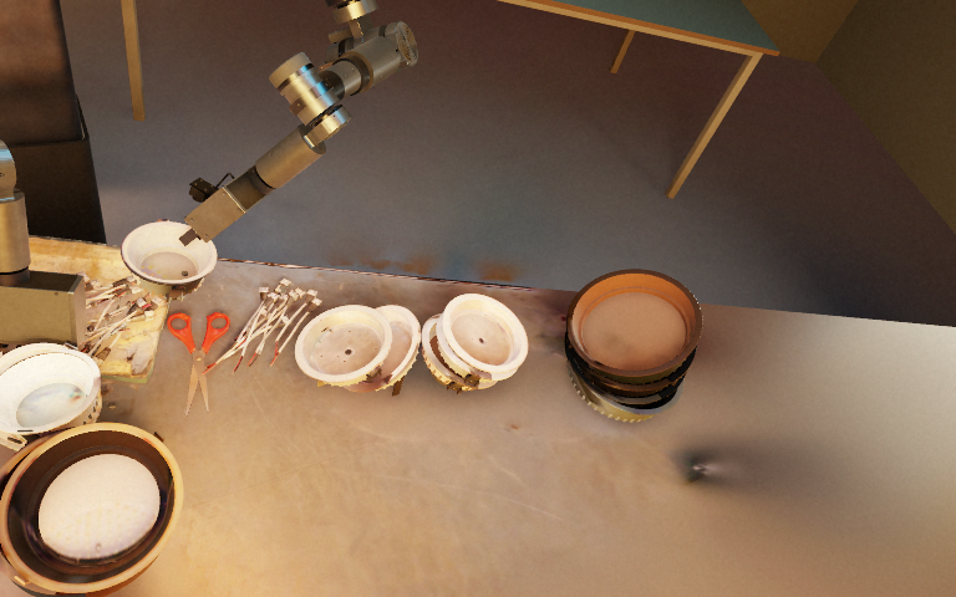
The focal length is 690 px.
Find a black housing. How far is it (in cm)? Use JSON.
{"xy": [74, 508], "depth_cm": 74.7}
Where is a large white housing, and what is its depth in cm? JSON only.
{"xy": [484, 333], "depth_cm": 108.8}
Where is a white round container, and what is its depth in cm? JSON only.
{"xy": [162, 258], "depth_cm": 101.8}
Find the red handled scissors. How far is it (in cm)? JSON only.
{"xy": [197, 363], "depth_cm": 99.2}
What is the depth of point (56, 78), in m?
1.136
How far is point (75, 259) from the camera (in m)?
1.054
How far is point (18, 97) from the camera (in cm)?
113.0
